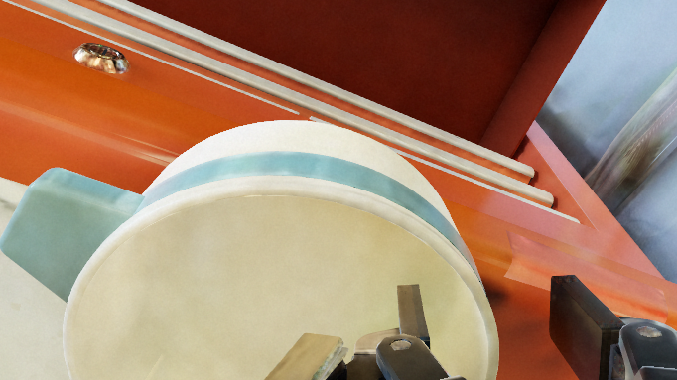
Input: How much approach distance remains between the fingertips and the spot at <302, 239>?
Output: around 0.029 m
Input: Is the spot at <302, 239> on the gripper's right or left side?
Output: left
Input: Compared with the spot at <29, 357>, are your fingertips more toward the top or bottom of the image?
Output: top
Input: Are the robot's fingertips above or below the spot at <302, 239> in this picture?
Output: below
